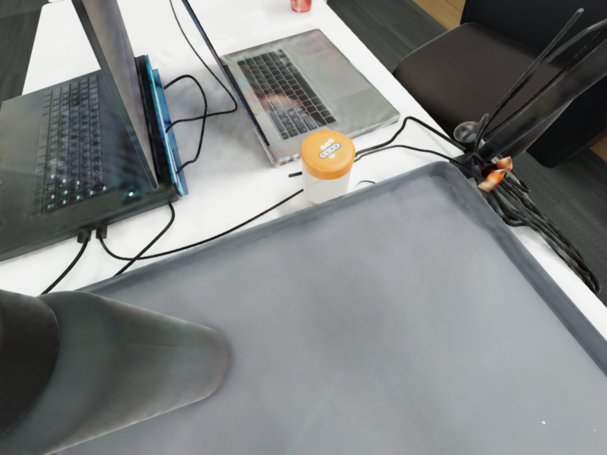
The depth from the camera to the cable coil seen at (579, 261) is 324 millimeters.
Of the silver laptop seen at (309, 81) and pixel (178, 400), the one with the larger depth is the silver laptop seen at (309, 81).
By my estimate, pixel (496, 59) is 875 millimeters from the camera.
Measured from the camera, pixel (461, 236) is 356 millimeters away.
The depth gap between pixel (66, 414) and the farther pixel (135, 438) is 157 millimeters.
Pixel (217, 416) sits 272 millimeters from the camera.
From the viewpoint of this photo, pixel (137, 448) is 262 millimeters away.
